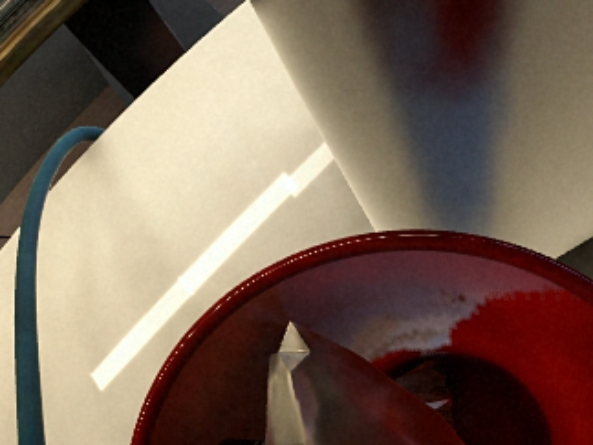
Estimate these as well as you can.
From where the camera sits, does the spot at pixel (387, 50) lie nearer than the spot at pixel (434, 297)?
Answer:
Yes.
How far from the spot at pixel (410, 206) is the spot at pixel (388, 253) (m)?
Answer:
0.030
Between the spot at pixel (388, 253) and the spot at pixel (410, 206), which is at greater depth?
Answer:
spot at pixel (410, 206)
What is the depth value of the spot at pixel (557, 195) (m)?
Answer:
0.102
